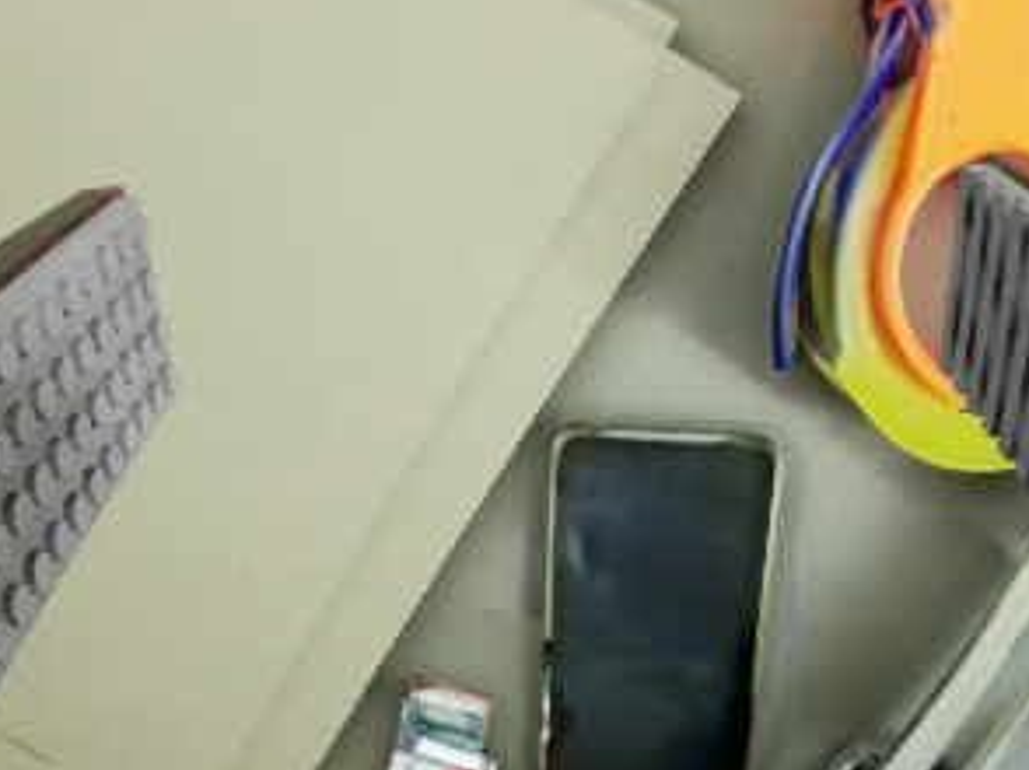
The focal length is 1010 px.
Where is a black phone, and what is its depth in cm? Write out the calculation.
Pixel: (708, 512)
Endpoints: (546, 621), (762, 630)
Apparent size = sqrt((762 - 546)**2 + (630 - 621)**2) = 216 px
Actual size ~ 7.5 cm
Distance = focal length * actual size / apparent size = 1010 * 7.5 / 216 = 35.1 cm
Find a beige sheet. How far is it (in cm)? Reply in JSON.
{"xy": [383, 558], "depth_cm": 34.3}
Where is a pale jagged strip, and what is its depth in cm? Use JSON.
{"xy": [901, 764], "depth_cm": 31.5}
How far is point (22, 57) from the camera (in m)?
0.31
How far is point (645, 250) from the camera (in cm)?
32.8
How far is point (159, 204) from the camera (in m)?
0.32
